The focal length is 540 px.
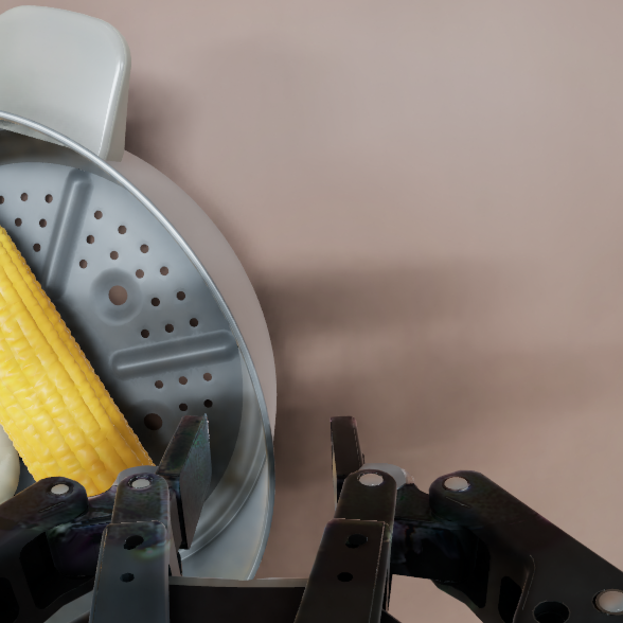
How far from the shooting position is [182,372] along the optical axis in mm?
242

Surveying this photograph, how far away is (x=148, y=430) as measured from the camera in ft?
0.823

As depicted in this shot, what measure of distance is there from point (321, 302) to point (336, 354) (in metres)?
0.025

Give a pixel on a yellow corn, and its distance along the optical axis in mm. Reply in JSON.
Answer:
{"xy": [21, 371], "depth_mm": 188}

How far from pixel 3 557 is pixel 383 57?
0.224m

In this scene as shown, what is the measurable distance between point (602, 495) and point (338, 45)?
0.907 feet

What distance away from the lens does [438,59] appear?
217 mm

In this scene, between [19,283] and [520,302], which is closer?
[19,283]

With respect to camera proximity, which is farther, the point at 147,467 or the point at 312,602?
the point at 147,467

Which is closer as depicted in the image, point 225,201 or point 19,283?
point 19,283

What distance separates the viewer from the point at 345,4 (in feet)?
0.692

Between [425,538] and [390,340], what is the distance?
0.143 m

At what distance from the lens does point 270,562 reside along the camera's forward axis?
0.273 m

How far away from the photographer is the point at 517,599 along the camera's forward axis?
0.095 meters

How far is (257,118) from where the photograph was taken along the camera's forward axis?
22.2cm

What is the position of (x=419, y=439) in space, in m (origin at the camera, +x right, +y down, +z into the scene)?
(0.052, 0.062, 0.258)

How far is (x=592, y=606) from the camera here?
0.068 m

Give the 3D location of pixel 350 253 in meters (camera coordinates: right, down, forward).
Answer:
(0.017, -0.025, 0.236)
